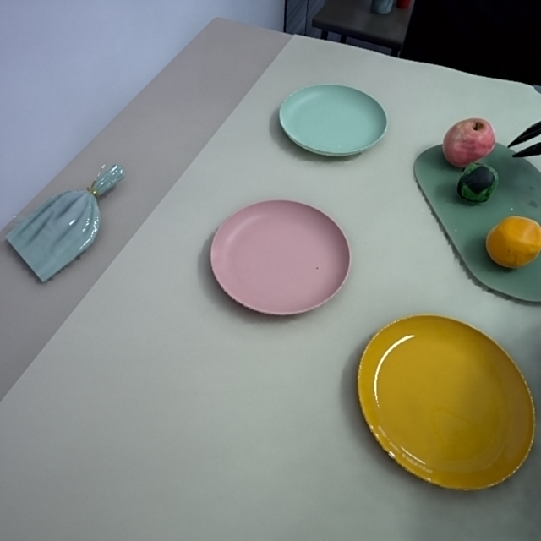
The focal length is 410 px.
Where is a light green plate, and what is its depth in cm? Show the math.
Pixel: (303, 116)
Opposite edges: (280, 119), (386, 119)
Size in pixels = 386 - 280 = 106 px
Actual size ~ 18.8 cm
Depth = focal length * actual size / size in pixels = 410 * 18.8 / 106 = 72.7 cm
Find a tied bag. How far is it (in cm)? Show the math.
Pixel: (46, 249)
Opposite edges: (20, 254), (124, 175)
Size in pixels = sqrt((124 - 20)**2 + (254 - 175)**2) = 131 px
Actual size ~ 18.3 cm
Depth = focal length * actual size / size in pixels = 410 * 18.3 / 131 = 57.3 cm
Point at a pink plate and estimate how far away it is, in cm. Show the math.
Pixel: (253, 250)
Opposite edges: (210, 257), (350, 257)
Size in pixels = 350 - 210 = 140 px
Actual size ~ 19.1 cm
Depth = focal length * actual size / size in pixels = 410 * 19.1 / 140 = 55.9 cm
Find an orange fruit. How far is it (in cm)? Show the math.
Pixel: (519, 237)
Opposite edges: (513, 216), (513, 267)
Size in pixels = 267 - 216 = 51 px
Actual size ~ 6.9 cm
Depth = focal length * actual size / size in pixels = 410 * 6.9 / 51 = 55.5 cm
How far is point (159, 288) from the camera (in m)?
0.551
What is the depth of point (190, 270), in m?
0.568
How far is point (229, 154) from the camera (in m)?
0.697
